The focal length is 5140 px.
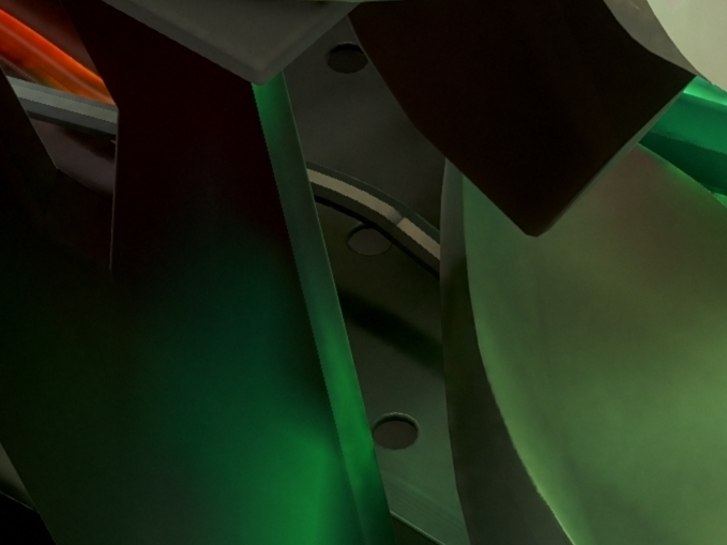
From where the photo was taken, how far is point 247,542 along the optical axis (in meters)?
0.606

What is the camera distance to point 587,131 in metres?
0.553

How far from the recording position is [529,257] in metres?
0.626

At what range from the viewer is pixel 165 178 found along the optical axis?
0.582 metres

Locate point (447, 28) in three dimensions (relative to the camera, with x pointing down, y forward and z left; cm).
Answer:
(-2.6, 55.7, -0.9)

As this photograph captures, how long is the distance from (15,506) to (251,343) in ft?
0.326

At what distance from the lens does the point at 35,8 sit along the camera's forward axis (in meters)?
0.712

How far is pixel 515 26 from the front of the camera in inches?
21.62

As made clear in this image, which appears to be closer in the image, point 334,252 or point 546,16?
point 546,16

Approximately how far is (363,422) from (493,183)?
0.036m

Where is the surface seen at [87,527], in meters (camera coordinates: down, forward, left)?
(0.031, 0.624, 0.034)

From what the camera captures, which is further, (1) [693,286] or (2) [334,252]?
(2) [334,252]

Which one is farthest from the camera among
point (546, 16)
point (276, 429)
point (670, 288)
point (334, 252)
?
point (334, 252)

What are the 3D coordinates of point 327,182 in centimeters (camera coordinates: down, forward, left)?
(-1.2, 67.5, 0.5)

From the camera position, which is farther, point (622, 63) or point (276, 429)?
point (276, 429)

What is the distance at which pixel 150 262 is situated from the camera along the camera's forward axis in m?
0.591

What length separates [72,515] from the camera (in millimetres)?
625

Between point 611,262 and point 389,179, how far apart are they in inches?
2.96

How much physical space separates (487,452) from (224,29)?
0.078 m

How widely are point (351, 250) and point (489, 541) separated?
0.126m

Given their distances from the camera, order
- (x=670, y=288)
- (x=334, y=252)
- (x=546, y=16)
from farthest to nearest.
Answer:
(x=334, y=252) > (x=670, y=288) > (x=546, y=16)

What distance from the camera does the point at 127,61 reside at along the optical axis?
576 mm

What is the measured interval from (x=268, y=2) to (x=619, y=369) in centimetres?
11.2
